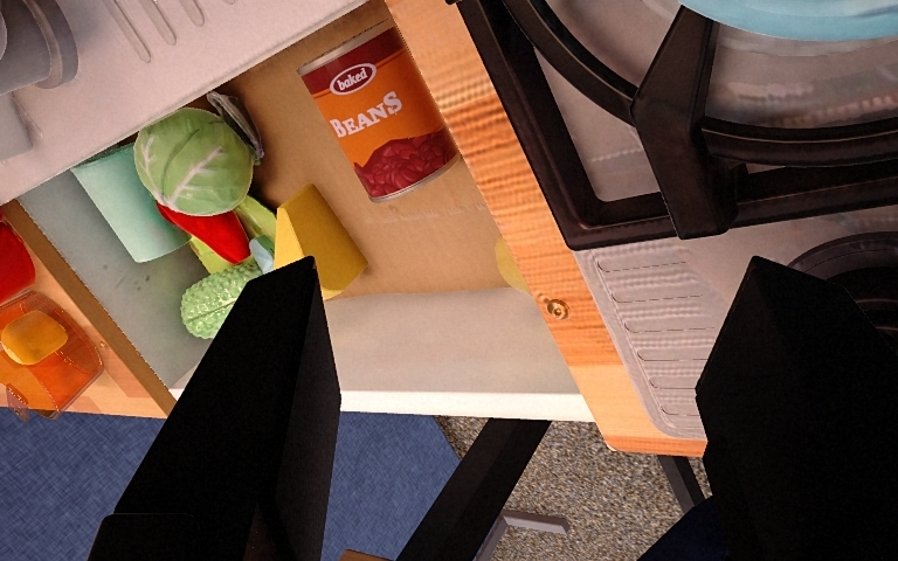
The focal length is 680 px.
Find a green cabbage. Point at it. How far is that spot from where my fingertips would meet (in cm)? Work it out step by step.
Where the fingertips would meet: pixel (523, 332), depth ≈ 9.4 cm
Green cabbage: pixel (207, 184), depth ≈ 35.4 cm
Ahead = object depth - fingertip depth = 35.4 - 9.4 = 26.0 cm
Right of the fingertips ≈ -13.6 cm
Down from the fingertips ≈ -5.7 cm
Straight-line distance = √(ahead² + right² + down²) = √(26.0² + (-13.6)² + (-5.7)²) = 29.9 cm
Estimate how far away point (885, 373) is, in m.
0.070
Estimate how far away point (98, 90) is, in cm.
26.1
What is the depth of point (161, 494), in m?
0.061
